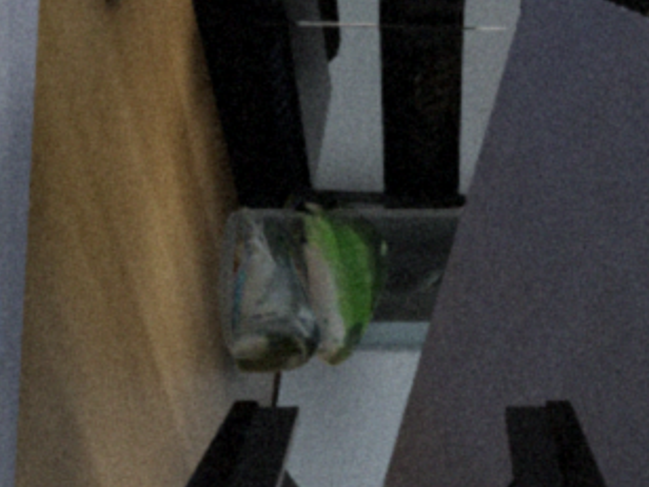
[request] Say which is nearer to the lens: pixel <32, 473> or the snack bag near <268, 355>.
[reply] Pixel <32, 473>
[request] How far is pixel <409, 28> from me, looking through this camera? No need to be exact.
[reply] 68 cm
[request] What distance separates pixel <298, 138> from the camera? No need to be exact.
[reply] 78 cm
[request] What's the depth to pixel <49, 317>? No need to be exact.
[reply] 43 cm
[request] What is the distance between the camera and pixel <186, 62>? No need to be exact.
[reply] 65 cm
[request] Find the real distance, not the image one, between the snack bag near <268, 355> and pixel <32, 473>. No need to be exact.
[reply] 35 cm
